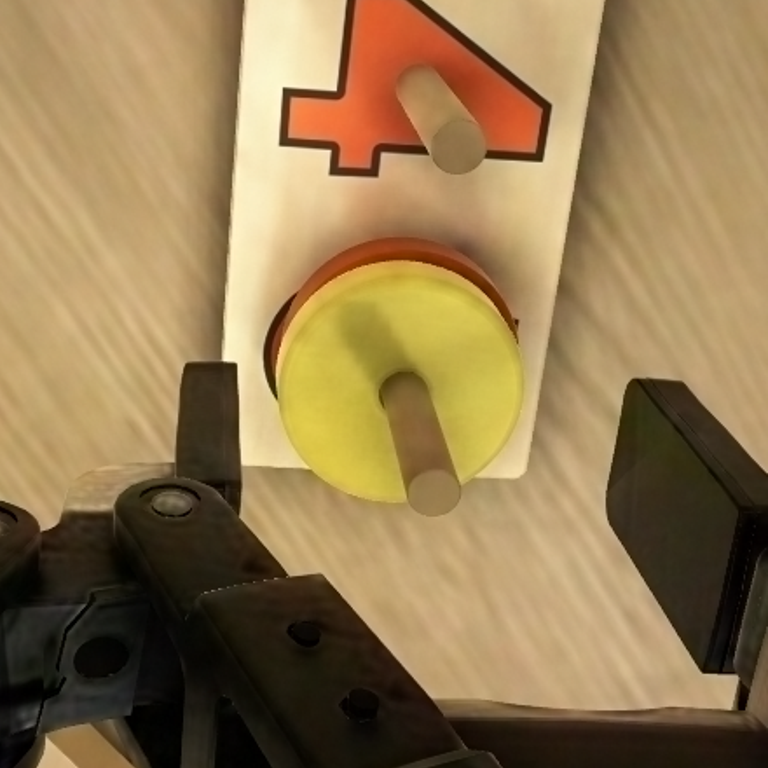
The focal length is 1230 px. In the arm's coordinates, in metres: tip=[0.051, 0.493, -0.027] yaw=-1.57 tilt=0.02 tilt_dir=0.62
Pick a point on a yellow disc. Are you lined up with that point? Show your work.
Yellow disc: at (433, 337)
Spot straight below the gripper: (389, 338)
Error right in the image ≈ 0.003 m
Error up in the image ≈ 0.008 m
Image right, in the arm's axes = (cos(yaw), sin(yaw)) = (cos(-1.57), sin(-1.57)) = (0.001, -1.000)
Image up, in the arm's axes = (-sin(yaw), cos(yaw)) = (1.000, 0.001)
Move = error right × image right + error up × image up = 0.003 × (0.001, -1.000) + 0.008 × (1.000, 0.001) = (0.008, -0.003) m
Target = tip + move = (0.051, 0.493) + (0.008, -0.003) = (0.059, 0.490) m
Length of the move = √(0.008² + (-0.003)²) = 0.009 m
Lined up (within 0.02 m)? 0.009 < 0.02, so yes
